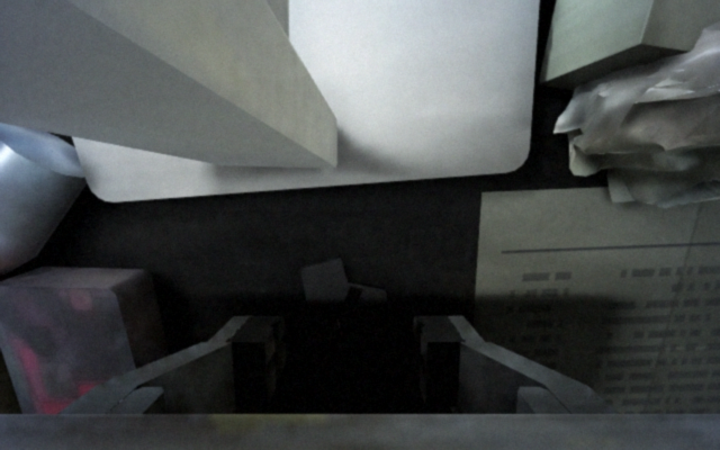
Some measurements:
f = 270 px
gripper-closest of the small dark bracket and the surface at (623,208):
small dark bracket
the surface at (324,271) depth along approach from the gripper tips (inches):
0.2
TCP correction for the surface at (324,271) (inches; positive means right and down):
-0.3, -0.8
fingertip approach offset of the surface at (297,402) (inches):
0.6
